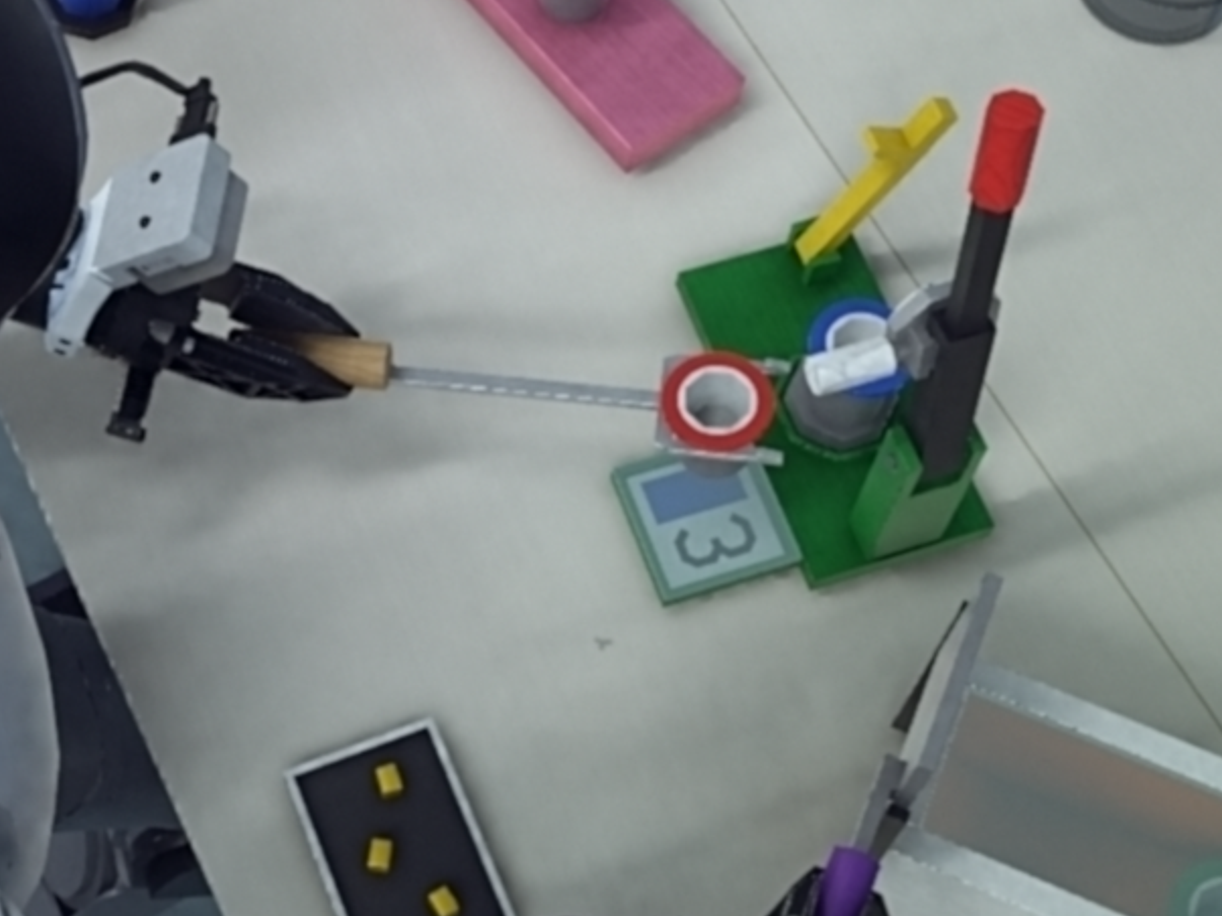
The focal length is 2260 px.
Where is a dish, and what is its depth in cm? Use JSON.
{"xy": [400, 898], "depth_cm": 88.3}
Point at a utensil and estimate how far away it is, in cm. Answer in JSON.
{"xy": [339, 353], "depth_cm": 91.1}
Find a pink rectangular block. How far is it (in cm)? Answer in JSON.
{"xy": [677, 88], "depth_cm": 104.9}
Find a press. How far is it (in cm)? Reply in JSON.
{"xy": [710, 548], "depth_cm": 95.1}
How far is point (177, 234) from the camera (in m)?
0.813
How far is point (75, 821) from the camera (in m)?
1.137
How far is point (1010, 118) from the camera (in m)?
0.738
